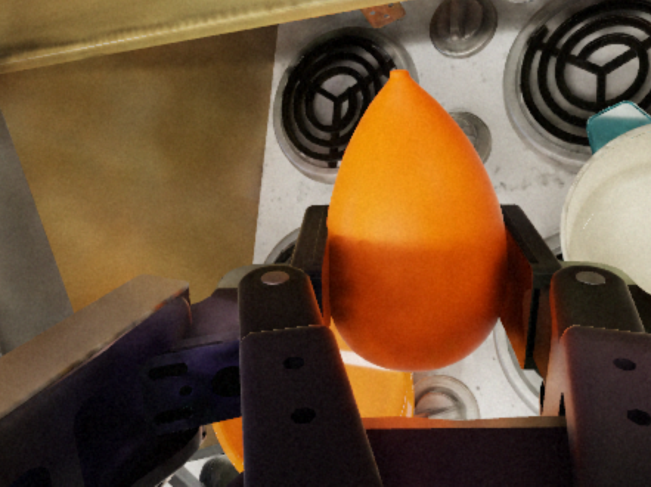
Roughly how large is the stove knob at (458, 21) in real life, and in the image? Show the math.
Real span ≈ 3.6 cm
Opposite edges: (442, 38), (478, 2)
Apparent span = sqrt((478 - 442)^2 + (38 - 2)^2) = 51 px
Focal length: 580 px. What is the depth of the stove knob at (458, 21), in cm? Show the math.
Depth = focal length * real span / apparent span = 580 * 3.6 / 51 = 40.9 cm
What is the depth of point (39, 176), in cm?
33.5
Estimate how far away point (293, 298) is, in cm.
8.7
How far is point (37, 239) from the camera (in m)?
0.238
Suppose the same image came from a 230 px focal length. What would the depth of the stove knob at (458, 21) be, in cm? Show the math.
Depth = focal length * real span / apparent span = 230 * 3.6 / 51 = 16.2 cm
